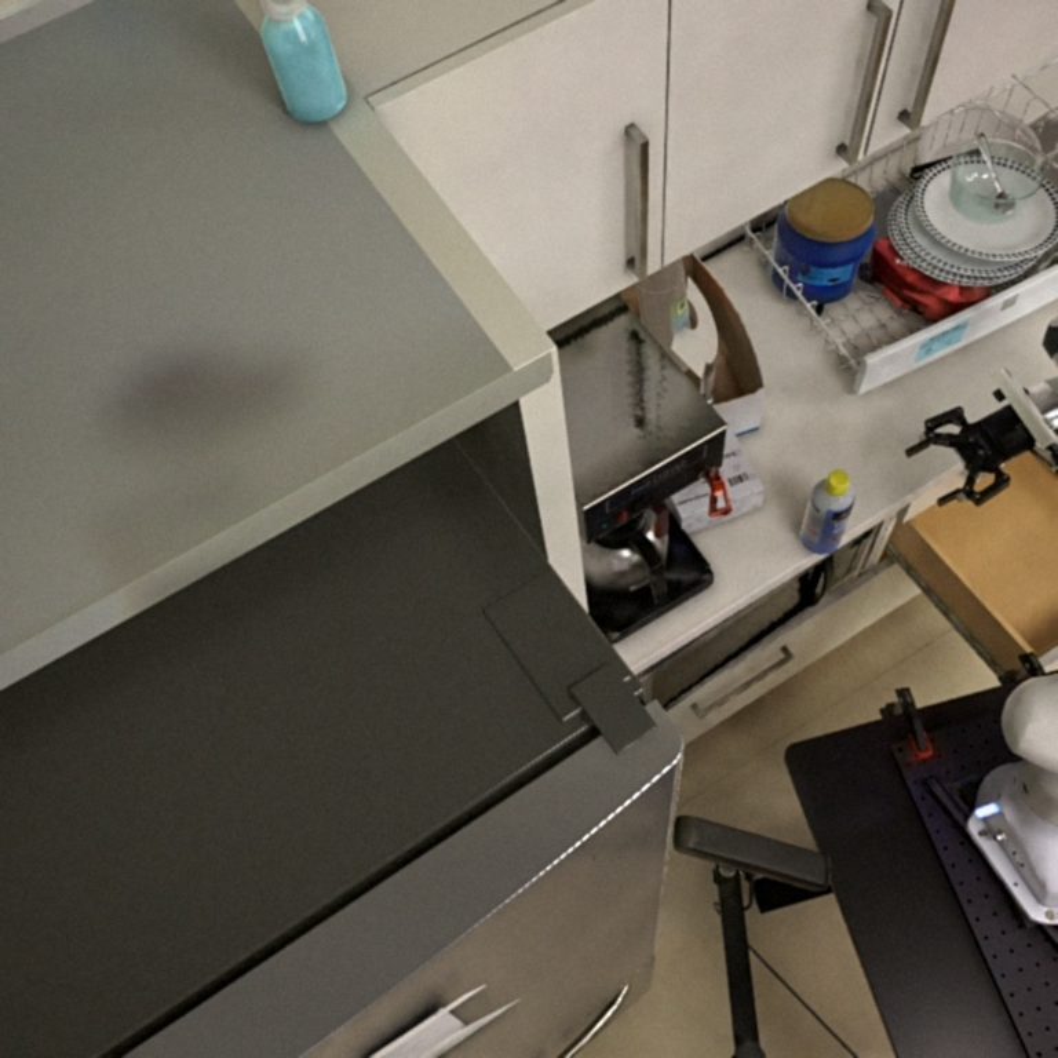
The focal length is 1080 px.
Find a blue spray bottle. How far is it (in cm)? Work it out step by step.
Pixel: (312, 76)
Opposite edges: (273, 66), (332, 46)
Span in the image = sqrt((332 - 273)^2 + (66 - 46)^2) = 62 px
Real span ≈ 5.6 cm
Depth = focal length * real span / span in the image = 1080 * 5.6 / 62 = 97.5 cm
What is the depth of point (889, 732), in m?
1.67
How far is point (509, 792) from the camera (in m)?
0.80
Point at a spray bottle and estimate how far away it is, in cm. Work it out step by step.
Pixel: (824, 537)
Opposite edges: (806, 509), (847, 523)
Span in the image = sqrt((847 - 806)^2 + (523 - 509)^2) = 43 px
Real span ≈ 6.6 cm
Depth = focal length * real span / span in the image = 1080 * 6.6 / 43 = 165.8 cm
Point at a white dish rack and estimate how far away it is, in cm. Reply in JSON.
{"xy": [948, 340], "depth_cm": 184.6}
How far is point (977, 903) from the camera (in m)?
1.53
